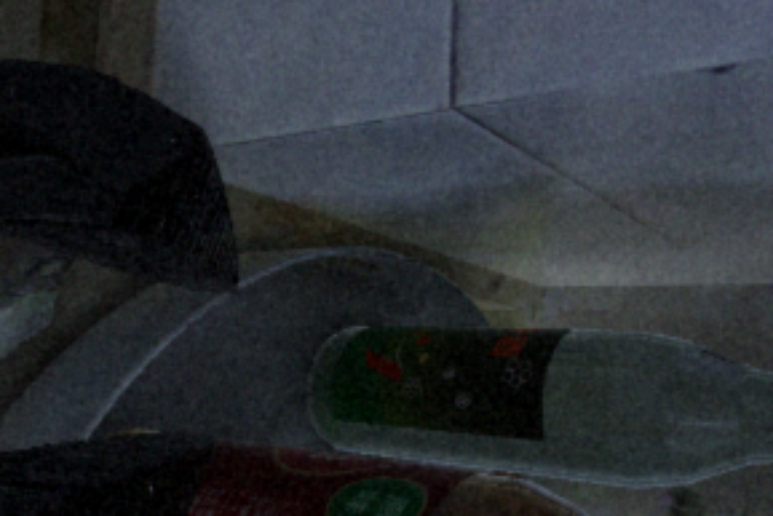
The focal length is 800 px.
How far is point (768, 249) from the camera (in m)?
0.332
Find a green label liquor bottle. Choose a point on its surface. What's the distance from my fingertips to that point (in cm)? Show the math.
Where the fingertips would meet: at (209, 362), depth ≈ 19.6 cm
Green label liquor bottle: at (632, 426), depth ≈ 26.7 cm
Forward = object depth - fingertip depth = 26.7 - 19.6 = 7.1 cm
Right of the fingertips ≈ 11.6 cm
Down from the fingertips ≈ 3.3 cm
Distance = √(forward² + right² + down²) = √(7.1² + 11.6² + 3.3²) = 14.0 cm
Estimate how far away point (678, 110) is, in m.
0.188
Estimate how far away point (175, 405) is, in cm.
29.2
